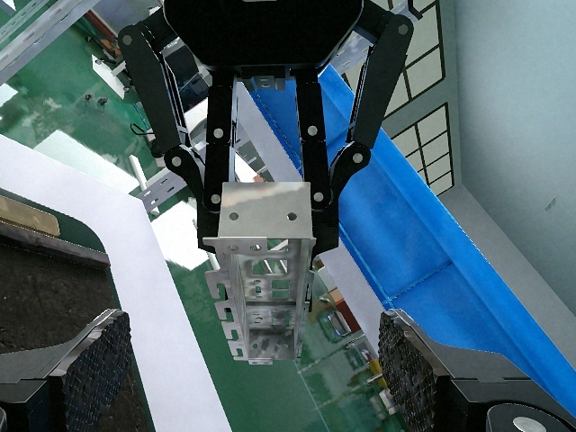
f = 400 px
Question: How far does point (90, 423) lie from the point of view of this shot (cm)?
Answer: Point (90, 423) sits about 7.8 cm away.

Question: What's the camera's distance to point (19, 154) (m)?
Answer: Looks like 0.645 m.

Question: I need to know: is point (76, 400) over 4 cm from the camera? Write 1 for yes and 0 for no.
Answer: 1

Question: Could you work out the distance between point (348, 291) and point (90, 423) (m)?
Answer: Roughly 0.231 m in a straight line.

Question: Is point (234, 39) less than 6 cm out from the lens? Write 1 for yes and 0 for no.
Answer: 0

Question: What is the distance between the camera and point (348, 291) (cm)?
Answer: Approximately 29.3 cm.

